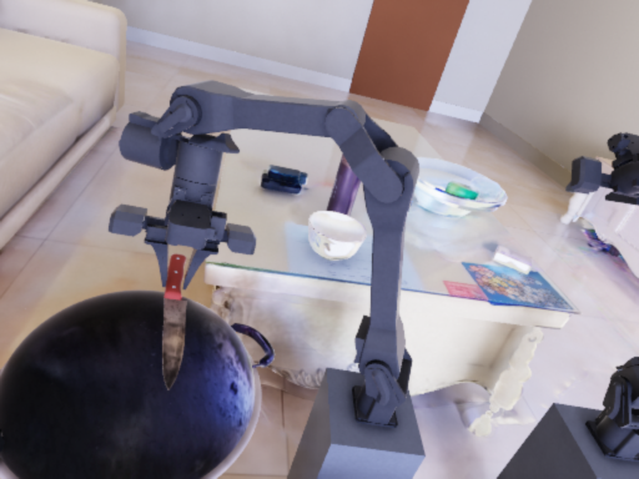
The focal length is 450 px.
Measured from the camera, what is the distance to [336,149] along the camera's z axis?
5.303ft

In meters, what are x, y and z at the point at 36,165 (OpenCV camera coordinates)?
(-0.940, -0.247, 1.492)

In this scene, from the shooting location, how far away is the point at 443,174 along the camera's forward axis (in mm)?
1473

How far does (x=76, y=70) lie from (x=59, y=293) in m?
1.019

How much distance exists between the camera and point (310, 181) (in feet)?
4.278

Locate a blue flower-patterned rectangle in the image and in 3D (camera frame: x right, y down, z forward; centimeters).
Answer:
[534, 291], at (51.5, 12.4, 107.2)

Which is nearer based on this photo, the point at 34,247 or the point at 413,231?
the point at 413,231

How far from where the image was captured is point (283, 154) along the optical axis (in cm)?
144.2

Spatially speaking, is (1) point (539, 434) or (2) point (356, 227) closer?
(1) point (539, 434)

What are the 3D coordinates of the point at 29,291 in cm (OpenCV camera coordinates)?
(-84.9, 15.2, 131.2)

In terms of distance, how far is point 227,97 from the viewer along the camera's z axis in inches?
20.52

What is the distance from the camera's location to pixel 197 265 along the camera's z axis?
2.024 feet

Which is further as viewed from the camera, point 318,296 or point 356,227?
point 356,227

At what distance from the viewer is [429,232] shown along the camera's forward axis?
47.58 inches

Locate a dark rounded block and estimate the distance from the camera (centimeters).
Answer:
[282,181], 118.1 centimeters

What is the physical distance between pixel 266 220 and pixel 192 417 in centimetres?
55.0

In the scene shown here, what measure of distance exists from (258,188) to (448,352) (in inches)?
25.05

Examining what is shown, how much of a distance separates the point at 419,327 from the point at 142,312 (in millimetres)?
648

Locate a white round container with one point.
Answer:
[333,235]

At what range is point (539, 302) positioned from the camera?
3.387 ft
